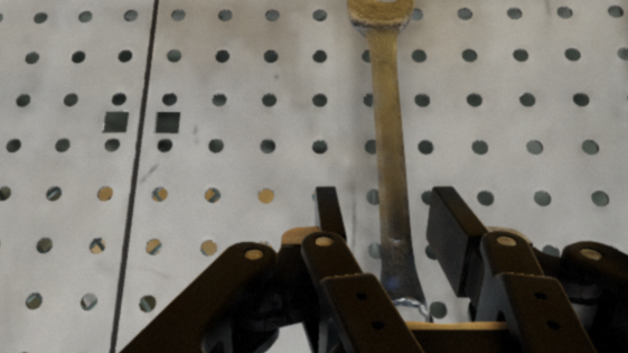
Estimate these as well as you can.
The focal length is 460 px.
How far should the fingers shift up or down, in the wrist frame, to be in line with the wrench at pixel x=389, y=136? I need it in inches. up: 0.8 inches
the move, not forward, that aims the claw at pixel x=185, y=243? I need it in inches. left: 3.2 inches, then down: 1.3 inches
In the left-right direction, how far is the wrench from the fingers? I need it in inches. right: 0.2 inches
How far must the fingertips go to be at pixel x=609, y=1? I need it in inches. about 7.3 inches
For alignment with pixel x=13, y=164, is a rightward move of the end effector required? Return a boolean. false
Distance of the wrench from the lens? I need it in inches. about 7.2 inches
Camera distance of pixel x=185, y=243? I need it in inches. about 8.3 inches
